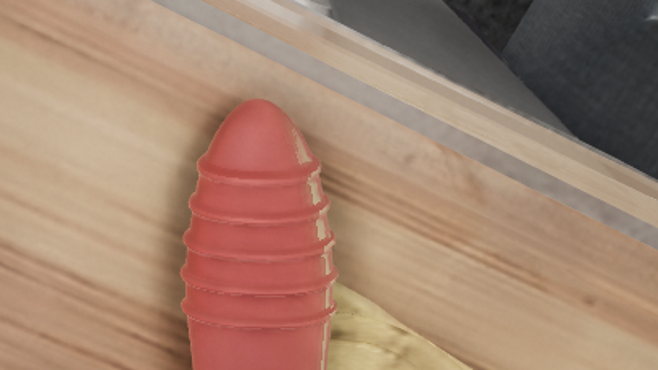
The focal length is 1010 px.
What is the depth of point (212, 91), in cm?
15.3
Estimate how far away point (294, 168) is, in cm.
14.5
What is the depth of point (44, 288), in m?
0.166
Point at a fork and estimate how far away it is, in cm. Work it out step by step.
Position in the image: (268, 349)
Edge pixels: (192, 365), (327, 365)
Apparent size = 327 − 192 = 135 px
Real size ≈ 2.1 cm
Distance from the camera = focal length × real size / apparent size = 1010 × 2.1 / 135 = 15.7 cm
